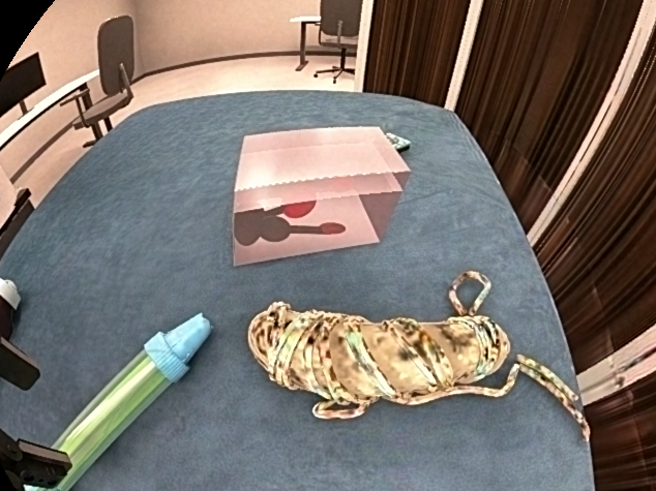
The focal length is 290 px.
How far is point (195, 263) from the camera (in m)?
0.21
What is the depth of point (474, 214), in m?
0.29
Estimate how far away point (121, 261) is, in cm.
20.3
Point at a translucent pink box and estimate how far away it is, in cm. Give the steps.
Pixel: (365, 213)
Opposite edges: (232, 239), (392, 214)
Span in the image = sqrt((392 - 232)^2 + (239 - 214)^2) = 162 px
Actual span ≈ 12.6 cm
Distance = focal length * actual span / span in the image = 290 * 12.6 / 162 = 22.6 cm
